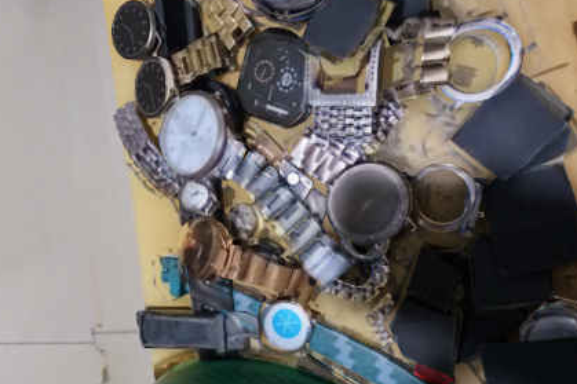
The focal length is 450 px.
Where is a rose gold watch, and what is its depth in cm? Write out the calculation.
Location: (219, 256)
Edges: (179, 233), (308, 302)
Size in the image = √((308 − 179)² + (302 − 233)²) = 146 px
Real size ≈ 8.3 cm
Distance from the camera = focal length × real size ÷ size in the image = 450 × 8.3 ÷ 146 = 25.6 cm
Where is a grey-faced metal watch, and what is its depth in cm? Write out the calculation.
Location: (357, 203)
Edges: (301, 170), (414, 223)
Size in the image = √((414 − 301)² + (223 − 170)²) = 125 px
Real size ≈ 6.3 cm
Distance from the camera = focal length × real size ÷ size in the image = 450 × 6.3 ÷ 125 = 22.7 cm
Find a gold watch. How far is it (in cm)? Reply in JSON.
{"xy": [221, 6], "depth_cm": 24.6}
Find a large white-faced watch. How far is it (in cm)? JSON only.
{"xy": [192, 142], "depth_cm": 25.0}
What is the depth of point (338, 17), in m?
0.22
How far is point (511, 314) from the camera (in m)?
0.21
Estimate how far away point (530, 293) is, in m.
0.21
